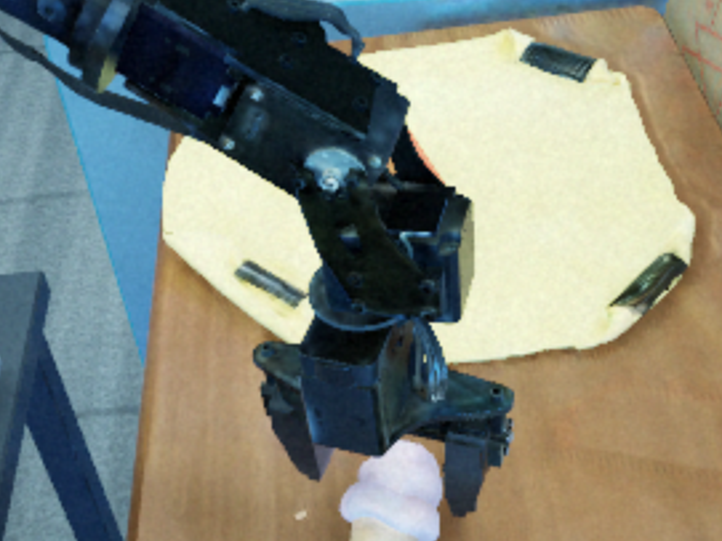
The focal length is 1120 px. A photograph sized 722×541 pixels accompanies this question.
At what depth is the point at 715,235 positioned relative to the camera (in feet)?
2.034

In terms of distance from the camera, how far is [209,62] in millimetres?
325

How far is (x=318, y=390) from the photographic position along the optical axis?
0.376 metres

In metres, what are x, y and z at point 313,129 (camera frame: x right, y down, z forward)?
(-0.014, -0.041, 0.326)

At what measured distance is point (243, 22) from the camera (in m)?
0.328

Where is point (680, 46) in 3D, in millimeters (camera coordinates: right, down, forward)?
(207, -146, 763)

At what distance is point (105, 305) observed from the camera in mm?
1654

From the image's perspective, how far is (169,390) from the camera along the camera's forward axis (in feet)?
1.852

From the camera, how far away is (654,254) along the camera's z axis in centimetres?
61.0

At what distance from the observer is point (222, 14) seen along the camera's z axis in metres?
0.326

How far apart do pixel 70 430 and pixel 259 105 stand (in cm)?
53.9

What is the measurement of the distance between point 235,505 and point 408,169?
0.209 metres

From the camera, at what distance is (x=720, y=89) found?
69.9 centimetres

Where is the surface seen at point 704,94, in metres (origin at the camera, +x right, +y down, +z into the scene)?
(0.211, -0.108, 0.723)

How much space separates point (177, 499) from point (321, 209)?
0.740 ft
